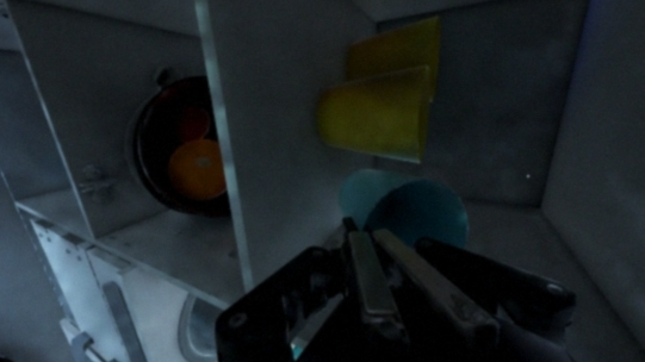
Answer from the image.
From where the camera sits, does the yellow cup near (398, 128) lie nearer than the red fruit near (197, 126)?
yes

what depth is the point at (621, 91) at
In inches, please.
6.7 inches

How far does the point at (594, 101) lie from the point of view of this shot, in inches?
8.0 inches

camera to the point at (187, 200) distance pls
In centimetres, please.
30.3 centimetres

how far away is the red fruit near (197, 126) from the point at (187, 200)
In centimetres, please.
9.2 centimetres

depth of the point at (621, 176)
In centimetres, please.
16.4 centimetres

